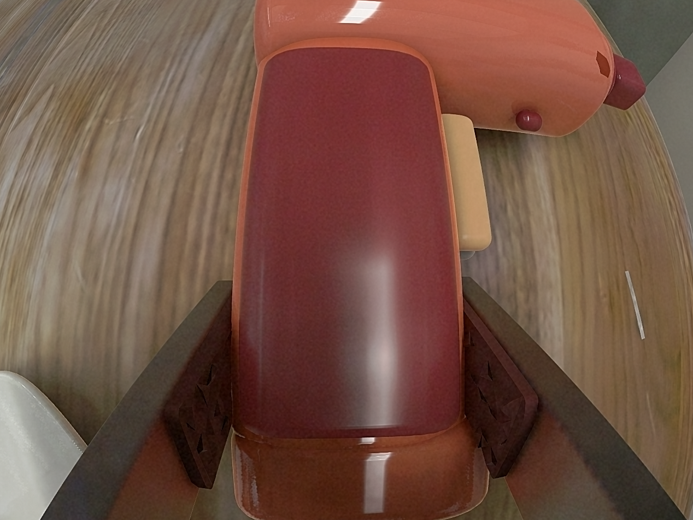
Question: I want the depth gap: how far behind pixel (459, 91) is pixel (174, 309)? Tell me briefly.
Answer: Looks like 1 inch.

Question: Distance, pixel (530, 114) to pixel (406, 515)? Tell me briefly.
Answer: approx 4 inches

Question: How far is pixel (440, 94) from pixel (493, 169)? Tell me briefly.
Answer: About 2 inches apart.

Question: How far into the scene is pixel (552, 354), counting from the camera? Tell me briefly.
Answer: I'd say 4 inches.

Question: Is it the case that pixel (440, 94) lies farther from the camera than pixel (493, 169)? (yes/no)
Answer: no

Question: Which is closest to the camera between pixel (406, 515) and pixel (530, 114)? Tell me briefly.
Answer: Pixel (406, 515) is in front.

